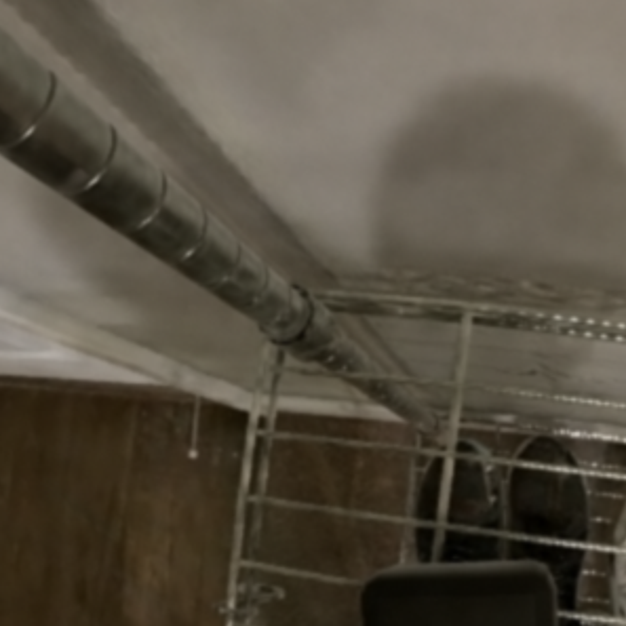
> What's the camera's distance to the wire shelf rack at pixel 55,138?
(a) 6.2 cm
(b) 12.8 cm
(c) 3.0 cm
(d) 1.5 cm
b
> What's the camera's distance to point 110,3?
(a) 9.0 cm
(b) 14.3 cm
b
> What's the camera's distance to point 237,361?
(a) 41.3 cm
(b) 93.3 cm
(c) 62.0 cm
c
